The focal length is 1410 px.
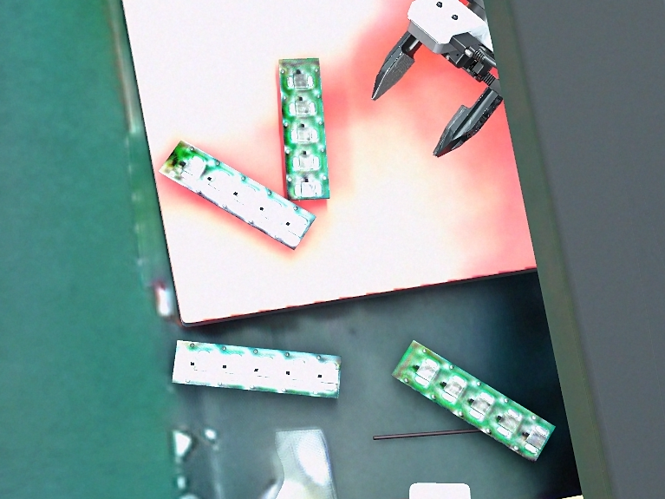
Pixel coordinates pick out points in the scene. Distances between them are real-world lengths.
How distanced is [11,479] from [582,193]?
2.810ft

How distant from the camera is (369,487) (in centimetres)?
130.4

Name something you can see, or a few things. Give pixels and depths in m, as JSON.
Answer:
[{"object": "board", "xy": [239, 202], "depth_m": 1.361}]

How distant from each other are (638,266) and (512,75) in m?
0.10

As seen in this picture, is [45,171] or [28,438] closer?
[28,438]

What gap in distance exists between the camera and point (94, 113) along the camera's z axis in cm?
142.9

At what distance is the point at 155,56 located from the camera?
4.736 ft

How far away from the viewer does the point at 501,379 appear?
135.0 centimetres

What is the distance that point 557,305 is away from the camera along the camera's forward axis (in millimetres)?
566

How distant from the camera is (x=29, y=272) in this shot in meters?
1.36

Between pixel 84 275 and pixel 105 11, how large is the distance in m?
0.29

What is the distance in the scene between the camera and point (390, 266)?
137.4 cm

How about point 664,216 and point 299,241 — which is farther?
point 299,241

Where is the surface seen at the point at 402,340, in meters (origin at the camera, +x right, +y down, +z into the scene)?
(0.068, 0.088, 1.358)

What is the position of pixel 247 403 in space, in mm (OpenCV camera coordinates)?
(-80, 145, 1327)

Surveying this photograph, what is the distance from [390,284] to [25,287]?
351mm

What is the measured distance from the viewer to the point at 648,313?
546mm

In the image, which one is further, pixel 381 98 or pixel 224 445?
pixel 381 98
